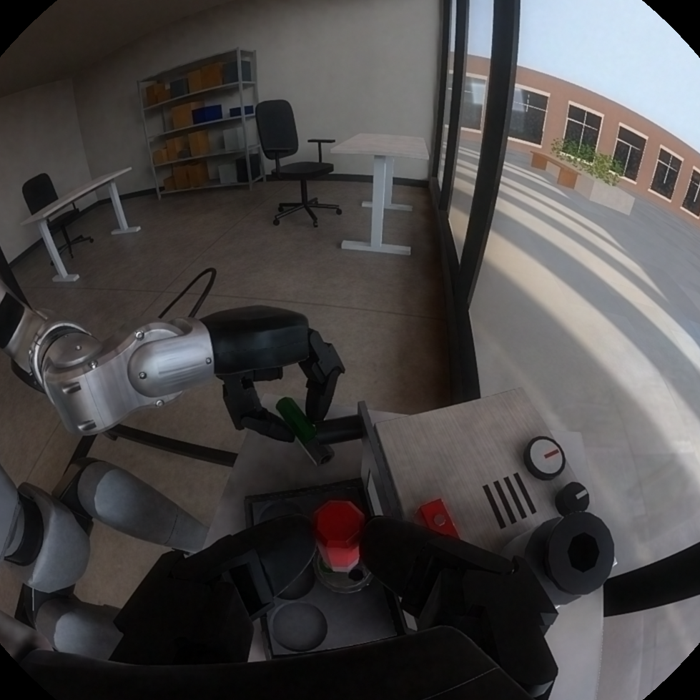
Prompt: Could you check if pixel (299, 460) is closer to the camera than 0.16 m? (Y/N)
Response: N

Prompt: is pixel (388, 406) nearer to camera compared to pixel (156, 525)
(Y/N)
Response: N

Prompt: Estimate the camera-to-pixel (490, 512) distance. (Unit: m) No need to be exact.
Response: Roughly 0.15 m

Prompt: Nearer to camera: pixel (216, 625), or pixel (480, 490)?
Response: Pixel (216, 625)

